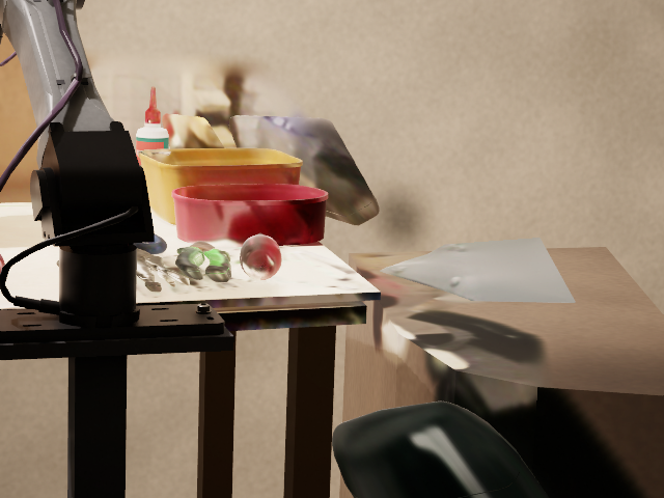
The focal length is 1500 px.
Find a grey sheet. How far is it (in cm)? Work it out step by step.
Pixel: (455, 264)
Opposite edges: (381, 270), (557, 270)
Size in the image = 557 − 381 = 176 px
Actual size ≈ 20.0 cm
Depth = focal length × actual size ÷ size in the image = 1500 × 20.0 ÷ 176 = 170.5 cm
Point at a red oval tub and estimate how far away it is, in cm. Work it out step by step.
Pixel: (258, 205)
Opposite edges: (175, 215), (325, 215)
Size in the image = 325 − 175 = 150 px
Actual size ≈ 17.0 cm
Depth = focal length × actual size ÷ size in the image = 1500 × 17.0 ÷ 150 = 170.0 cm
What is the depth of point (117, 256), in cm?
119.1
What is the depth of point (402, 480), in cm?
141.2
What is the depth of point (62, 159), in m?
1.192
